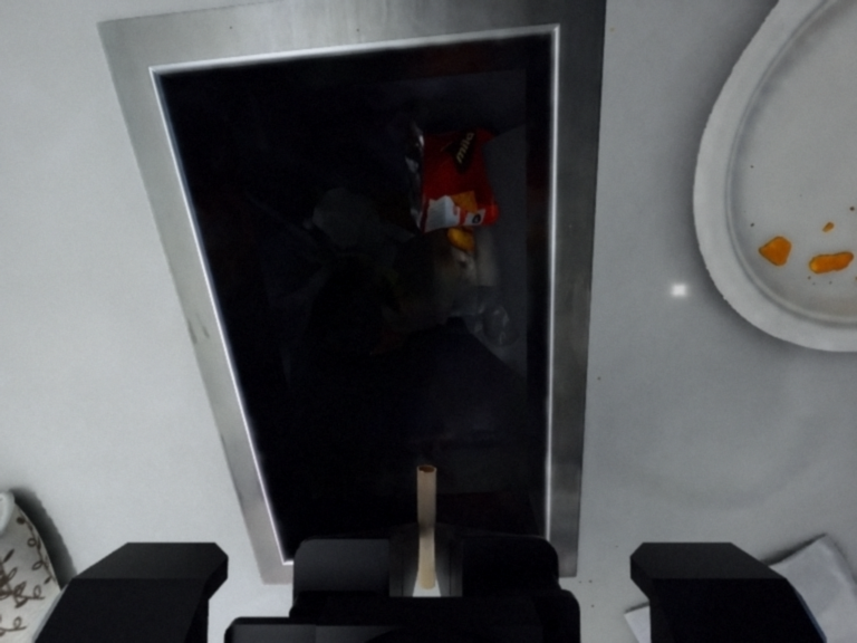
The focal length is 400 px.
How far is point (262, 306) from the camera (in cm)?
22.8
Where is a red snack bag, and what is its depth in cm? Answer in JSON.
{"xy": [452, 161], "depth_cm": 44.2}
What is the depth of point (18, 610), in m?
0.22
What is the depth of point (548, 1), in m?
0.14
